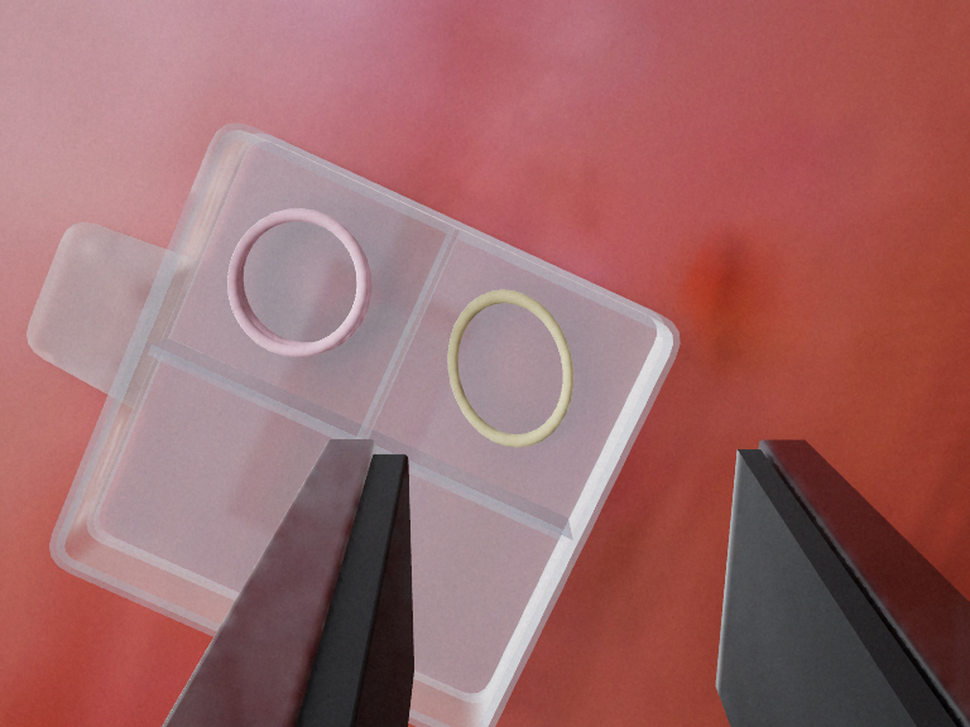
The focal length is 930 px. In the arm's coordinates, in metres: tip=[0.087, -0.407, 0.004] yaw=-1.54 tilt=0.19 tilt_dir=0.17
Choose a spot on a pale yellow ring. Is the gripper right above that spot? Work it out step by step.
Pale yellow ring: pixel (493, 298)
Spot straight below the gripper: (543, 440)
Error right in the image ≈ -0.007 m
Error up in the image ≈ 0.021 m
Image right, in the arm's axes = (cos(yaw), sin(yaw)) = (cos(-1.54), sin(-1.54)) = (0.031, -1.000)
Image up, in the arm's axes = (-sin(yaw), cos(yaw)) = (1.000, 0.031)
Move = error right × image right + error up × image up = -0.007 × (0.031, -1.000) + 0.021 × (1.000, 0.031) = (0.021, 0.008) m
New position = tip + move = (0.087, -0.407) + (0.021, 0.008) = (0.108, -0.399) m
Distance to move = √(0.021² + 0.008²) = 0.022 m
Lined up (within 0.02 m)? 0.022 ≥ 0.02, so no
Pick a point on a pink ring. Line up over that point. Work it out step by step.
Pink ring: pixel (301, 352)
Spot straight below the gripper: (543, 440)
Error right in the image ≈ -0.035 m
Error up in the image ≈ 0.014 m
Image right, in the arm's axes = (cos(yaw), sin(yaw)) = (cos(-1.54), sin(-1.54)) = (0.031, -1.000)
Image up, in the arm's axes = (-sin(yaw), cos(yaw)) = (1.000, 0.031)
Move = error right × image right + error up × image up = -0.035 × (0.031, -1.000) + 0.014 × (1.000, 0.031) = (0.013, 0.035) m
New position = tip + move = (0.087, -0.407) + (0.013, 0.035) = (0.100, -0.372) m
Distance to move = √(0.013² + 0.035²) = 0.037 m
Lined up before moving (within 0.02 m)? 0.037 ≥ 0.02, so no
